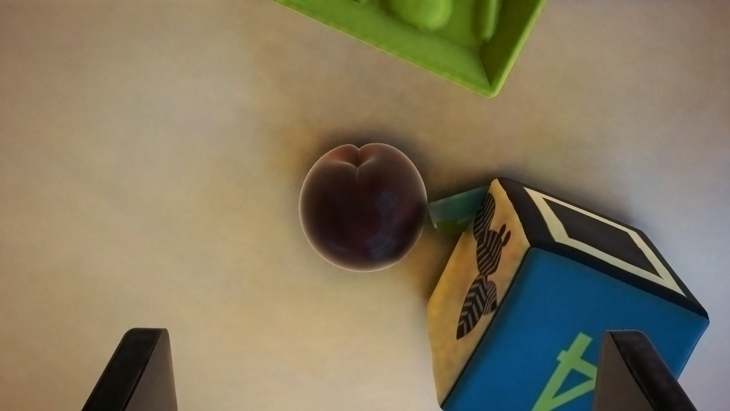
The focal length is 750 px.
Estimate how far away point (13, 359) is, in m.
0.38
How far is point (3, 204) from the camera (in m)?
0.35
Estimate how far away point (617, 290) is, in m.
0.27
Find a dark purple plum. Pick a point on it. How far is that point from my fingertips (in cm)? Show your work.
Where the fingertips would meet: at (385, 347), depth ≈ 14.3 cm
Dark purple plum: at (377, 207), depth ≈ 29.3 cm
Forward = object depth − fingertip depth = 29.3 − 14.3 = 15.0 cm
Right of the fingertips ≈ 0.1 cm
Down from the fingertips ≈ -2.6 cm
Straight-line distance = √(forward² + right² + down²) = √(15.0² + 0.1² + (-2.6)²) = 15.2 cm
